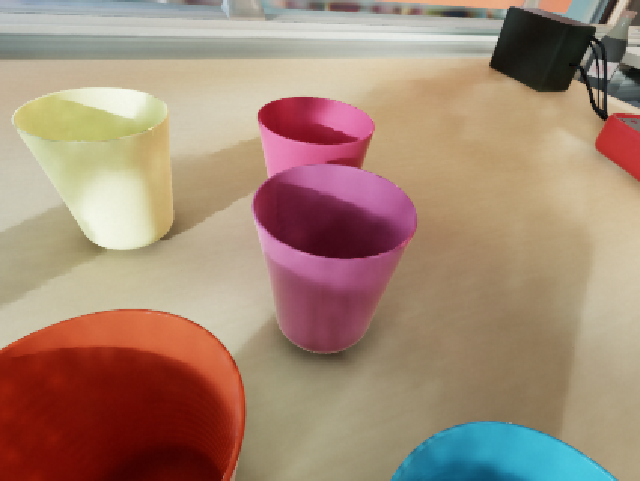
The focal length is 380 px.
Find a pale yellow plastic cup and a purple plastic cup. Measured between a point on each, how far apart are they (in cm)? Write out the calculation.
Pale yellow plastic cup: pixel (130, 140), depth ≈ 20.4 cm
Purple plastic cup: pixel (344, 263), depth ≈ 15.1 cm
Difference in the image plane ≈ 13.2 cm
Depth difference = 20.4 - 15.1 = 5.3 cm
Straight-line distance = √(difference in the image plane² + depth difference²) = √(13.2² + 5.3²) = 14.2 cm
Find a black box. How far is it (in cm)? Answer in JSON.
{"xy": [554, 42], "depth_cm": 61.1}
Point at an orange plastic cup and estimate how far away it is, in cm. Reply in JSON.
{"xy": [130, 424], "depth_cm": 14.8}
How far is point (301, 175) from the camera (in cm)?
20.3
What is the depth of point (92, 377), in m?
0.13
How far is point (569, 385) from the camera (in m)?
0.22
